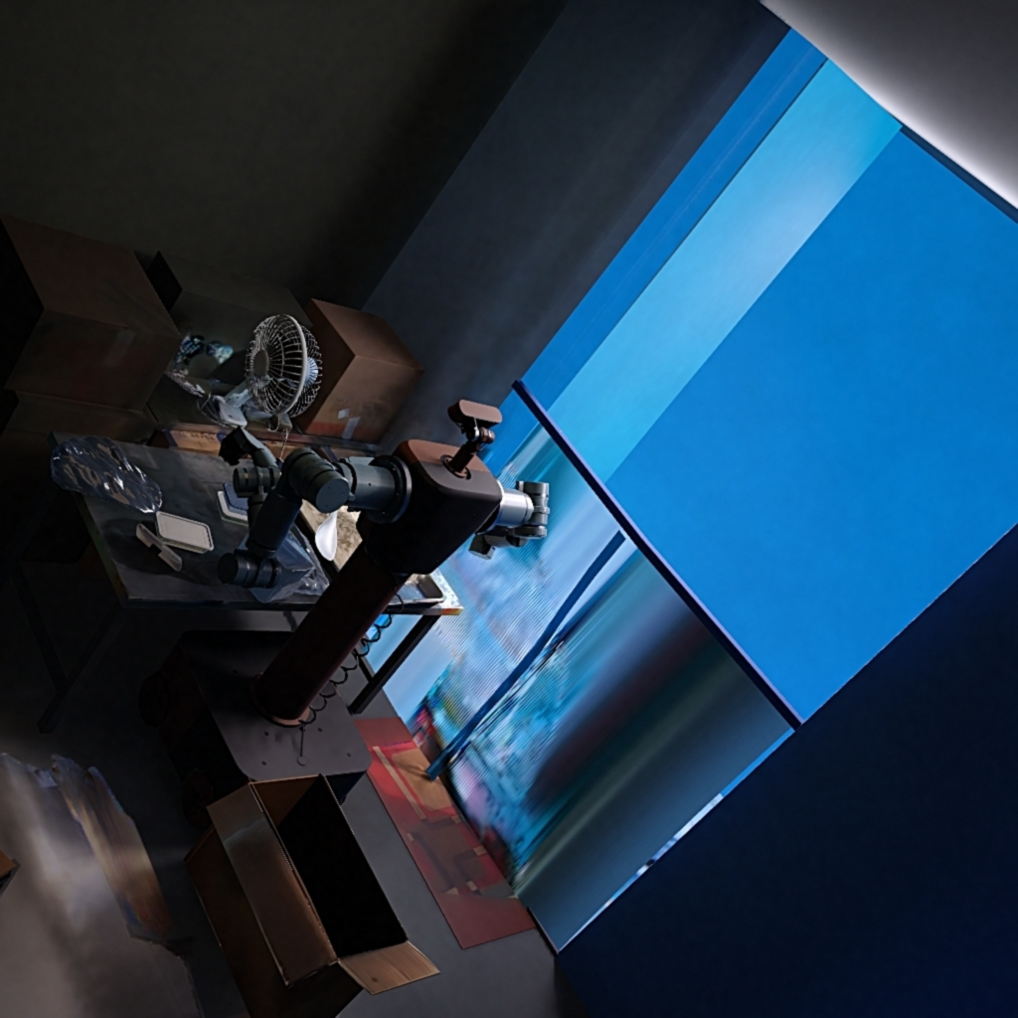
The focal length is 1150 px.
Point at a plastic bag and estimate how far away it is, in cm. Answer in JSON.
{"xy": [107, 478], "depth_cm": 296.5}
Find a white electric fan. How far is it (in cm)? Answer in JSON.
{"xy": [270, 354], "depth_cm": 347.0}
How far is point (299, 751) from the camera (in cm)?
313.6
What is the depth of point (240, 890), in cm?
284.0
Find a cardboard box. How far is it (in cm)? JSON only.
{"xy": [212, 443], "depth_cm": 346.5}
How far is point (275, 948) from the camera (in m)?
2.598
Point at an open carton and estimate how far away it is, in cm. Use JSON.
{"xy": [307, 873], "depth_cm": 301.0}
